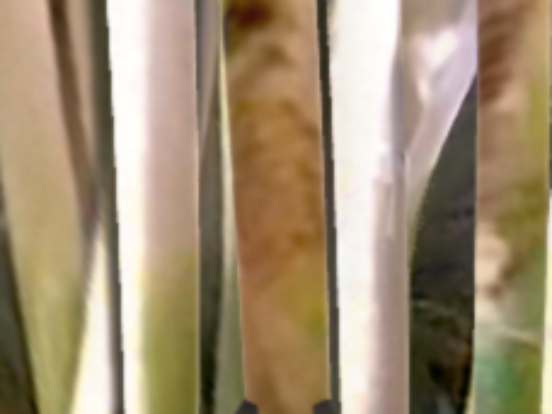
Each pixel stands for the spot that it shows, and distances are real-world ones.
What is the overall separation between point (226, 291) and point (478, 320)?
7.3 centimetres

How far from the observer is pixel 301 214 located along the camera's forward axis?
102 millimetres

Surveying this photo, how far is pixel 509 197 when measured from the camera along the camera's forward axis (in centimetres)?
13.9

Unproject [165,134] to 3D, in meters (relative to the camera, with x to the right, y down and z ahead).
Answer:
(-0.024, -0.015, 0.122)

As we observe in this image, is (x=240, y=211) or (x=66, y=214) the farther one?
(x=66, y=214)

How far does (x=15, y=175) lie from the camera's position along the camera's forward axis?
15.9 centimetres

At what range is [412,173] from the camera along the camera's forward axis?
0.528 ft

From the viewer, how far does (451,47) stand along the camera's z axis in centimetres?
16.3

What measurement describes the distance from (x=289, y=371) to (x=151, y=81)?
69mm

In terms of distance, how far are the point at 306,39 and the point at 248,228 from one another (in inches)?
1.45

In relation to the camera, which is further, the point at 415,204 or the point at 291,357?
the point at 415,204

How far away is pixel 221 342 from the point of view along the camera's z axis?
159mm

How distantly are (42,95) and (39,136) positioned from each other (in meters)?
0.012

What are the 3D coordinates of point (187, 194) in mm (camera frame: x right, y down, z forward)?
(-20, -2, 125)

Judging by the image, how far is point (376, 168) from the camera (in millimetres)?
135

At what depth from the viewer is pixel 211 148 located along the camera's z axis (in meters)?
0.152
